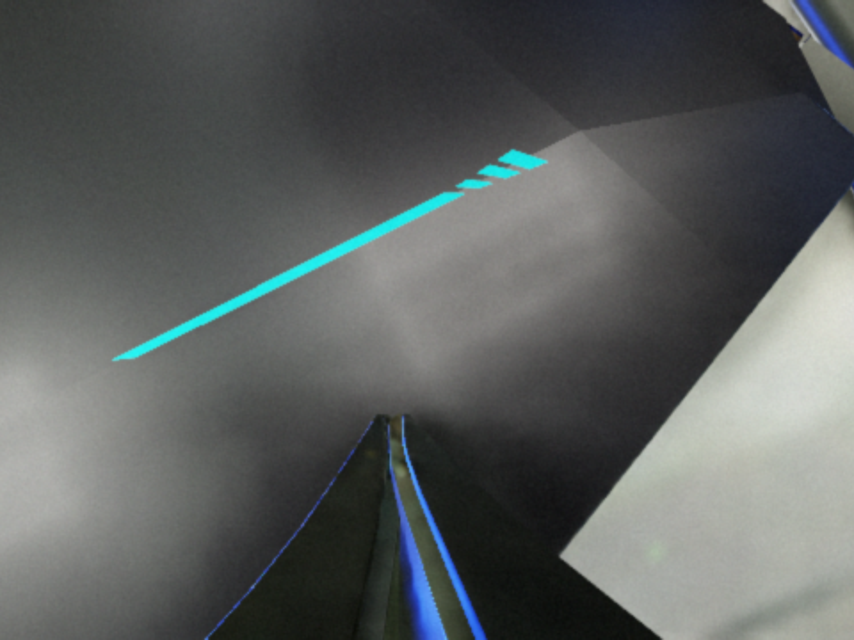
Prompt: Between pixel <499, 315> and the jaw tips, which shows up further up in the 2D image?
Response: pixel <499, 315>

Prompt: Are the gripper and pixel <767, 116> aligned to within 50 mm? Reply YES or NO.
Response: NO

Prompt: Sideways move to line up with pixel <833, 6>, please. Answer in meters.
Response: 0.113 m to the right

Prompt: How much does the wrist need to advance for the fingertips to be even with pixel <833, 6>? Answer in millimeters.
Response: 90 mm

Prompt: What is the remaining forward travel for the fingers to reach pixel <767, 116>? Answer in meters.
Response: 0.049 m

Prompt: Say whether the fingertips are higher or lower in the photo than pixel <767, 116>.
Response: lower

